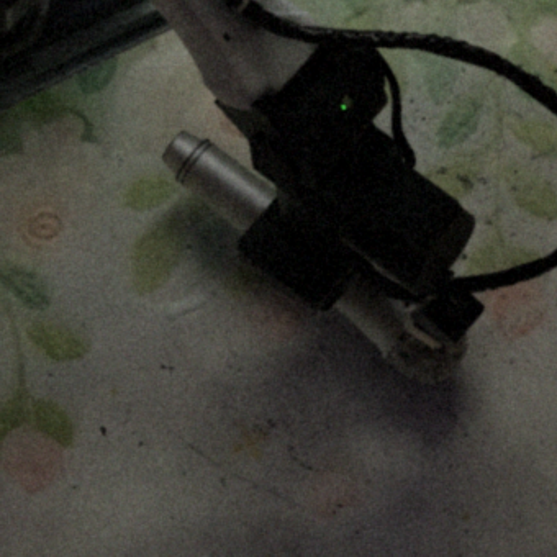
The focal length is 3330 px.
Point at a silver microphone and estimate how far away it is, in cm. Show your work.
Position in the image: (205, 166)
Opposite edges: (199, 198), (232, 158)
Size in pixels = √((232 − 199)² + (198 − 158)²) = 52 px
Physical size ≈ 3.4 cm
Depth = focal length × physical size / size in pixels = 3330 × 3.4 / 52 = 217.7 cm
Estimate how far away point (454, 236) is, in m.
1.98
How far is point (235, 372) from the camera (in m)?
2.19
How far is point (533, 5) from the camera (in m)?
2.27
